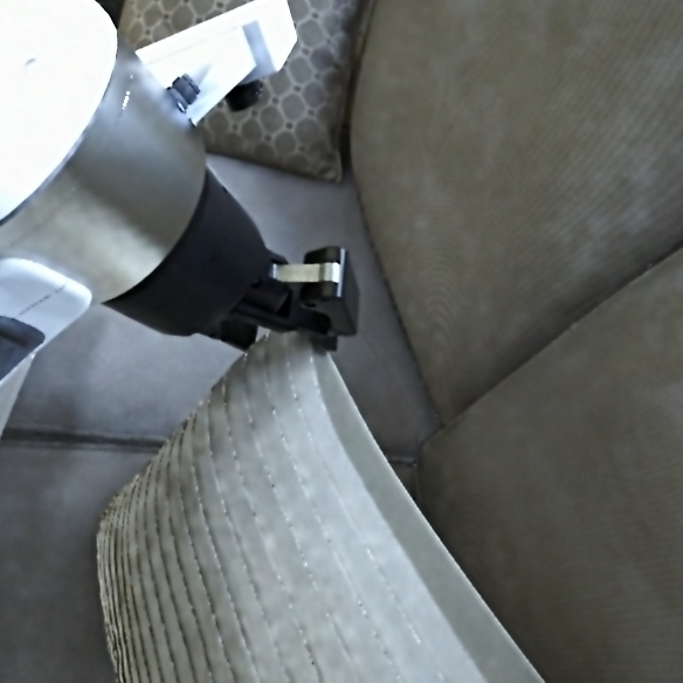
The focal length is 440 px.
[INFO] point (400, 152) depth value: 0.596 metres.
[INFO] 3D distance between point (609, 315) and point (605, 661): 0.187 metres.
[INFO] point (495, 61) observed depth: 0.443 metres.
